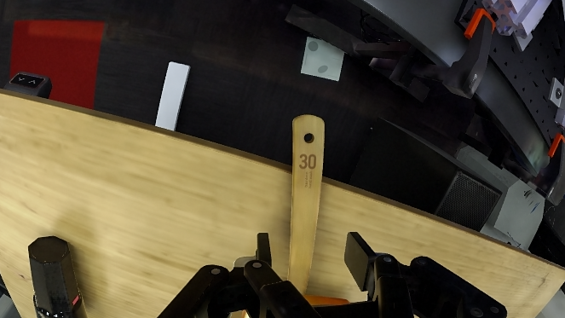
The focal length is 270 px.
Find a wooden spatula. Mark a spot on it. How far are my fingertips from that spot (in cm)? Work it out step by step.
Where the fingertips would meet: at (307, 244), depth ≈ 16.7 cm
Wooden spatula: at (306, 176), depth ≈ 20.2 cm
Ahead = object depth − fingertip depth = 20.2 − 16.7 = 3.5 cm
Right of the fingertips ≈ 0.6 cm
Down from the fingertips ≈ -4.4 cm
Total distance = √(ahead² + right² + down²) = √(3.5² + 0.6² + (-4.4)²) = 5.7 cm
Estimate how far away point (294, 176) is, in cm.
20.2
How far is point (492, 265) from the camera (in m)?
0.26
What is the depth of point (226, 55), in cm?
87.4
